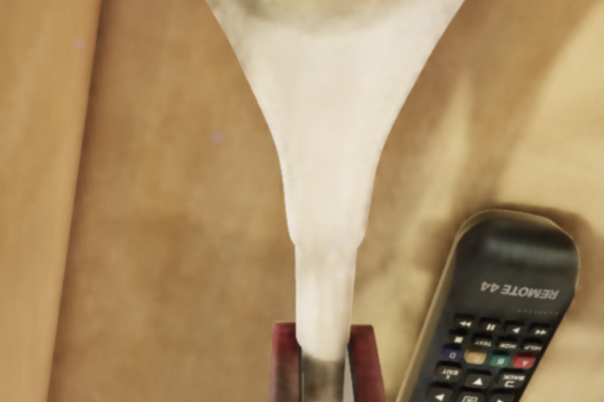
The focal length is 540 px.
[INFO] the black remote control z-depth: 7 in.
[INFO] the black remote control horizontal side vs hand: Right.
